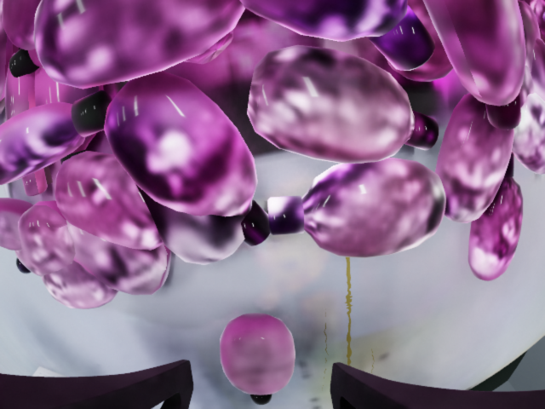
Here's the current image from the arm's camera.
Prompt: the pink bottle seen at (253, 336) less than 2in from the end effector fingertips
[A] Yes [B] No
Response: [A]

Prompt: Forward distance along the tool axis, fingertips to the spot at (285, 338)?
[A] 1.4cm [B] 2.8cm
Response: [B]

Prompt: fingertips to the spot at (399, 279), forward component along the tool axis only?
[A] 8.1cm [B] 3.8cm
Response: [B]

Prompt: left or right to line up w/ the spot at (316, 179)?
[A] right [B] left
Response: [A]

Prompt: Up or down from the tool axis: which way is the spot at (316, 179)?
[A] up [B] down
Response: [A]

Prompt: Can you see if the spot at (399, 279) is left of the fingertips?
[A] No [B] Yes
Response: [A]

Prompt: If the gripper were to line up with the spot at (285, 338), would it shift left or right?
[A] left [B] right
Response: [B]

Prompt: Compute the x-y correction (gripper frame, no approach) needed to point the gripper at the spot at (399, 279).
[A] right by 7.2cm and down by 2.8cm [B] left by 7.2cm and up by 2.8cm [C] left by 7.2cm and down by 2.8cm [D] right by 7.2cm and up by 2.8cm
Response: [D]

